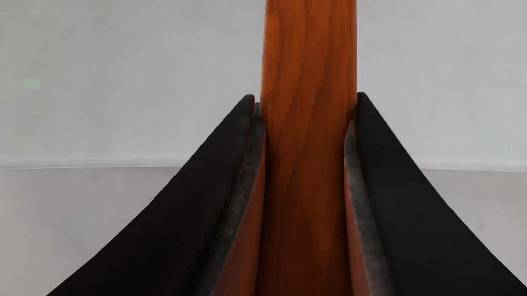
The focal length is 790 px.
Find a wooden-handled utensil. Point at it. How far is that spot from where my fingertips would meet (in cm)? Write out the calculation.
Where the fingertips would meet: at (311, 125), depth ≈ 12.0 cm
Wooden-handled utensil: at (306, 140), depth ≈ 10.8 cm
Ahead = object depth - fingertip depth = 10.8 - 12.0 = -1.2 cm
Right of the fingertips ≈ 0.0 cm
Down from the fingertips ≈ 0.1 cm
Straight-line distance = sqrt(ahead^2 + right^2 + down^2) = sqrt((-1.2)^2 + 0.0^2 + 0.1^2) = 1.2 cm
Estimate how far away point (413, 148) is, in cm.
21.9
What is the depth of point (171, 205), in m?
0.089
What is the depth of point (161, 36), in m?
0.217
